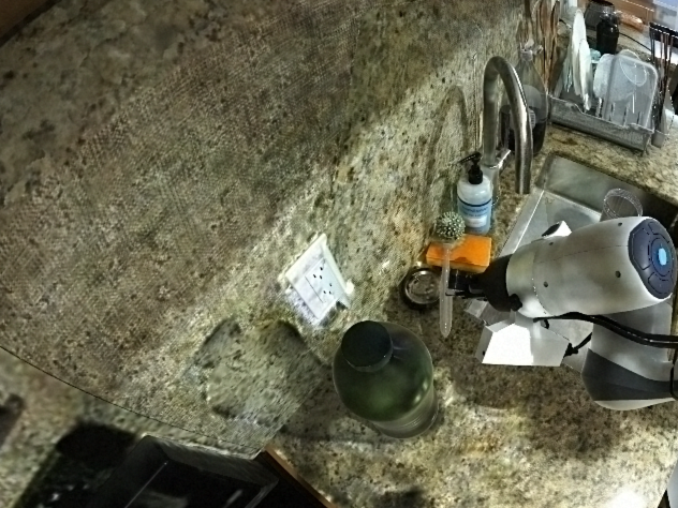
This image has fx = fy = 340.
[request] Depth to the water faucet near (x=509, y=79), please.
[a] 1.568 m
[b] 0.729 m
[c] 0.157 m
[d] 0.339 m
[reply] [d] 0.339 m
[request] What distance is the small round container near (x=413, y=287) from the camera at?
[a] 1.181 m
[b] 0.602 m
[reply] [b] 0.602 m
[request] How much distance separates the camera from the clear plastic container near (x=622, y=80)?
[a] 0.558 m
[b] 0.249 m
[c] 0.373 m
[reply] [a] 0.558 m
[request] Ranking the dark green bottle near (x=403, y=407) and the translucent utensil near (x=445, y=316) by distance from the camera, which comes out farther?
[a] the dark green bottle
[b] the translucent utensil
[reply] [b] the translucent utensil
